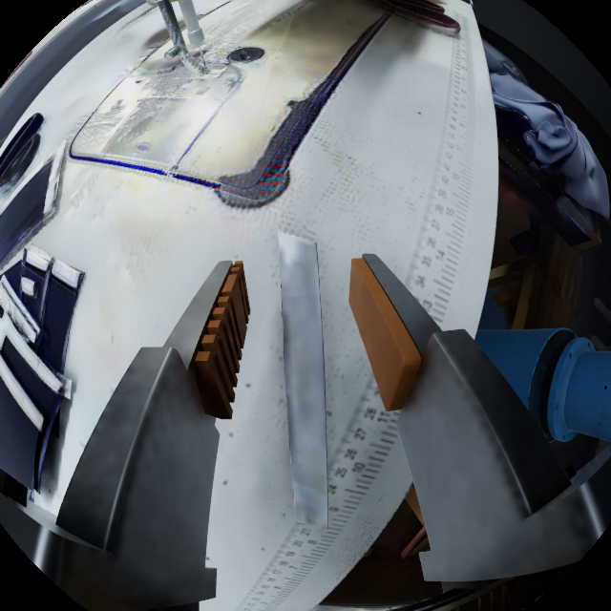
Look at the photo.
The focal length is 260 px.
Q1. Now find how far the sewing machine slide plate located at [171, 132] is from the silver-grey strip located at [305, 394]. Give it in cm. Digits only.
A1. 15.2

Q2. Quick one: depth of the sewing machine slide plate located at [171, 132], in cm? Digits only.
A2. 10.8

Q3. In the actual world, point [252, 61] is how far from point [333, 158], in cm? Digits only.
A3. 10.7

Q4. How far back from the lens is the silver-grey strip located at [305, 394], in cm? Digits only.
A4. 9.5

